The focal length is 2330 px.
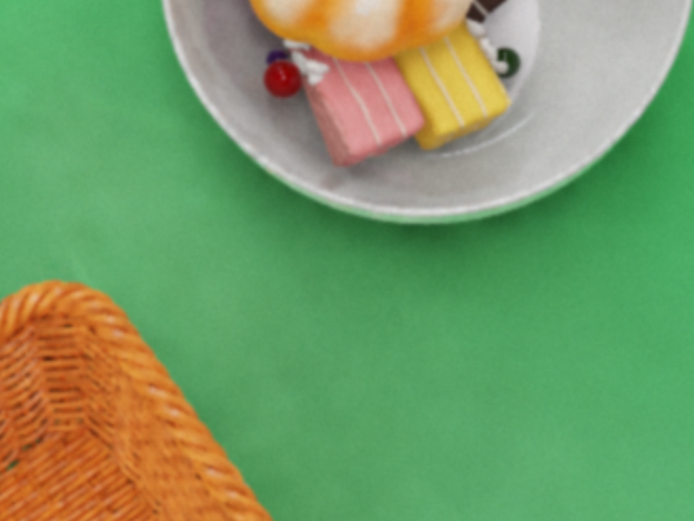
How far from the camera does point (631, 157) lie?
3.111ft

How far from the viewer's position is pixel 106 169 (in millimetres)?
957

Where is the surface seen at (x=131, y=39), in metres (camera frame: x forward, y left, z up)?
(0.968, 0.090, 0.092)

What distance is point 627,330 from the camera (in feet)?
3.065

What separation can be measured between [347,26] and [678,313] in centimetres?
18.1

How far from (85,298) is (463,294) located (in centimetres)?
16.6

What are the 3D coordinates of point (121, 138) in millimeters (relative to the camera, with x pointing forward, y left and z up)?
(960, 93, 51)

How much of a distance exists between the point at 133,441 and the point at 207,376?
0.055 m

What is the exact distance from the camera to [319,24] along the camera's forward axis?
88.0 cm

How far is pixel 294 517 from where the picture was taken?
925 millimetres

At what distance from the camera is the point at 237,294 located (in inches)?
37.17

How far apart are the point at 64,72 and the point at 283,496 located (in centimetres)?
19.9

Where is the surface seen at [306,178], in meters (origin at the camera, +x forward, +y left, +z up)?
(0.903, 0.016, 0.032)

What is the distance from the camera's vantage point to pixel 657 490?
921 mm

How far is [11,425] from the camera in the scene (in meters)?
0.910

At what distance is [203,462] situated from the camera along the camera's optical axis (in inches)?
33.10
